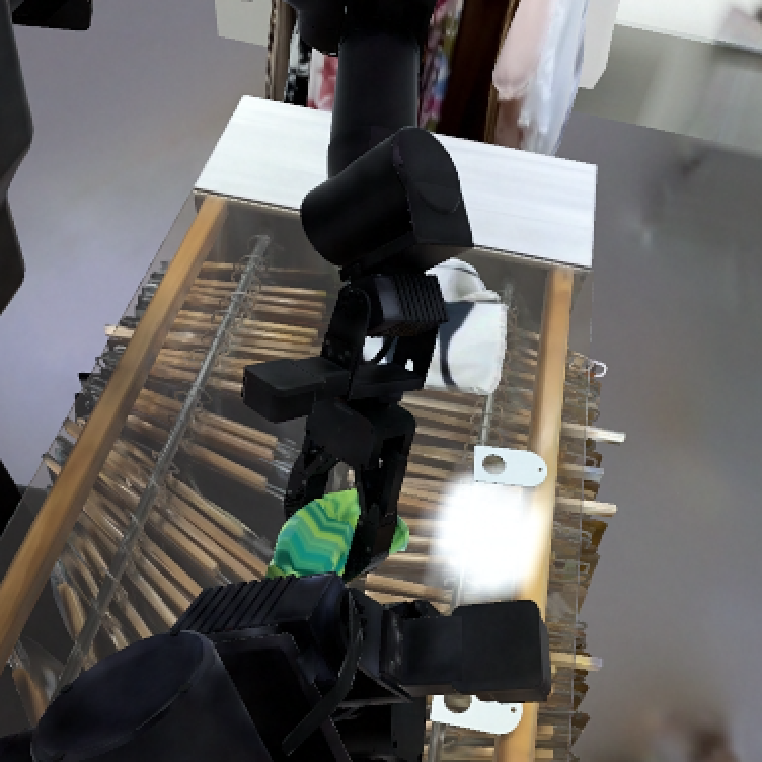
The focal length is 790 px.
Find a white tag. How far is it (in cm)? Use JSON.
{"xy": [519, 467], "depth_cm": 94.1}
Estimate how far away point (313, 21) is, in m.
0.765
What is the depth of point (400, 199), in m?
0.608
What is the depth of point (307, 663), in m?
0.366
